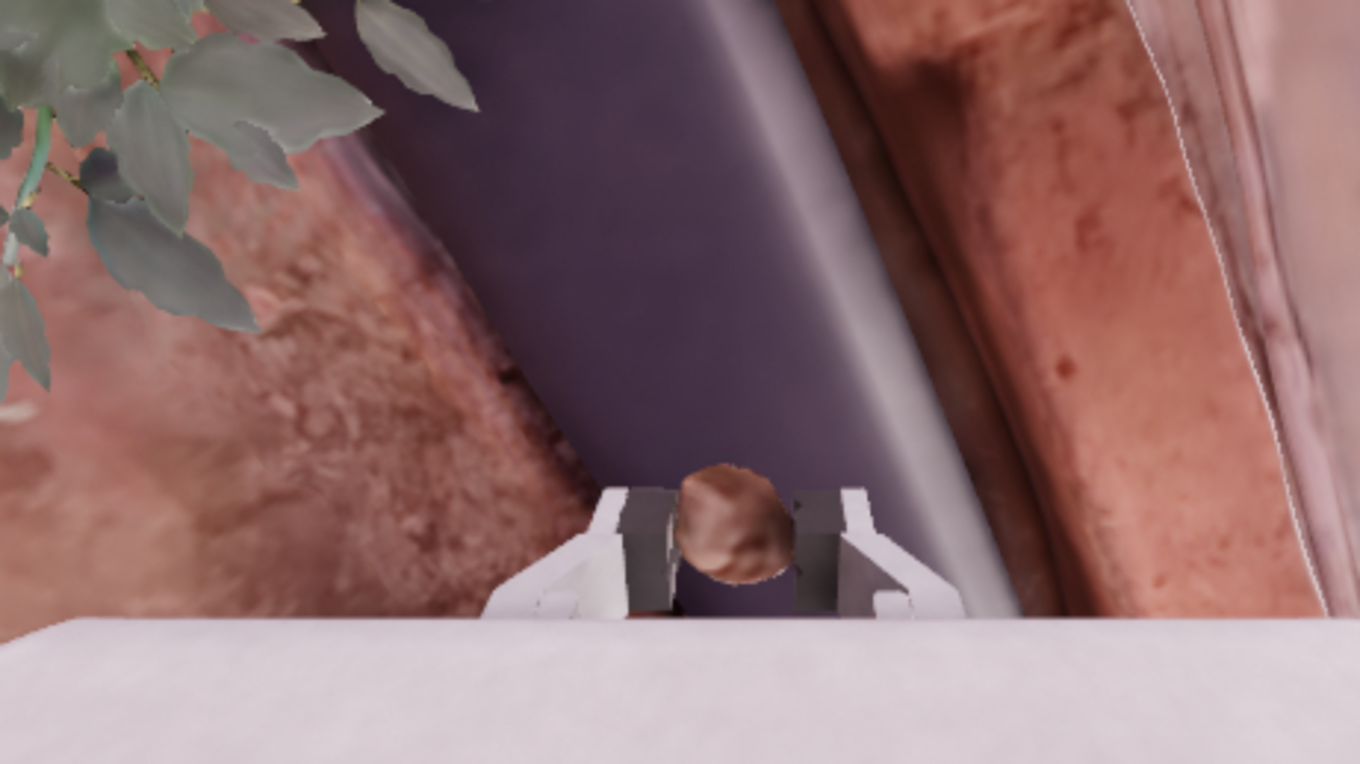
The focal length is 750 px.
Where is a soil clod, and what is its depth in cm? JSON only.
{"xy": [756, 529], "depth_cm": 15.4}
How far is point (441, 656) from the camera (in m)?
0.097
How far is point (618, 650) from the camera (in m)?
0.098
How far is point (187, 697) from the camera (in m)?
0.091
